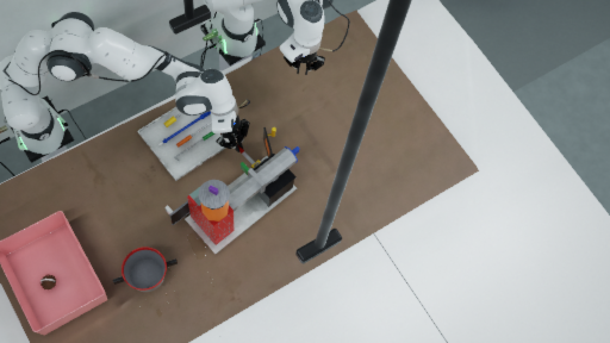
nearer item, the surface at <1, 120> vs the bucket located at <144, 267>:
the bucket located at <144, 267>
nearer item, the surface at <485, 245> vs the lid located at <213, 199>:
the lid located at <213, 199>
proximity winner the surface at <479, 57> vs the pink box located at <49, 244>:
the pink box located at <49, 244>
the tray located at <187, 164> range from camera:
255cm
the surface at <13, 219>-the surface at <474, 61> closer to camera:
the surface at <13, 219>
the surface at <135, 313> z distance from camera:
234cm
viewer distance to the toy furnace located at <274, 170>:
236cm
